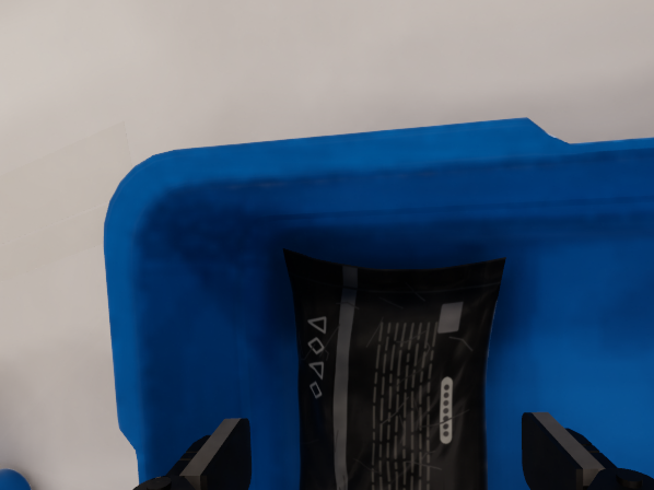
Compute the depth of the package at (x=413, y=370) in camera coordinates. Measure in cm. 15.2
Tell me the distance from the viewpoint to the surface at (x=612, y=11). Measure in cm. 16.0
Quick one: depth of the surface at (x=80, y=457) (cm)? 23.8
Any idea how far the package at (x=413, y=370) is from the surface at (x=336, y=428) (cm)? 3.7
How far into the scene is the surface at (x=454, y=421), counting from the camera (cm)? 15.0
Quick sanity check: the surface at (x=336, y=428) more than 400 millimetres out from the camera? nope
